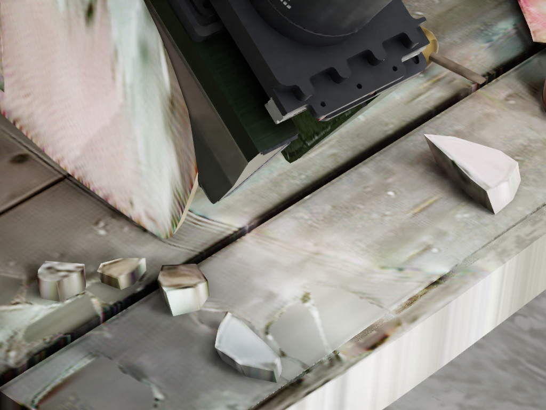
The camera depth at the point at (x=37, y=210) is 1076 millimeters.
The range from the camera to the grey chip near (x=247, y=353) is 985 millimeters.
The distance separating the grey chip near (x=247, y=353) and the small chunky fragment near (x=62, y=275) is roughly 99 millimeters.
The camera sees the point at (x=45, y=231) at a depth of 1062 millimeters.
From the lens, the point at (x=505, y=228) is about 1085 millimeters away.
The pink chip near (x=480, y=167) sits 1104 millimeters from the camera.
From the lens, the point at (x=29, y=38) is about 1084 millimeters away.
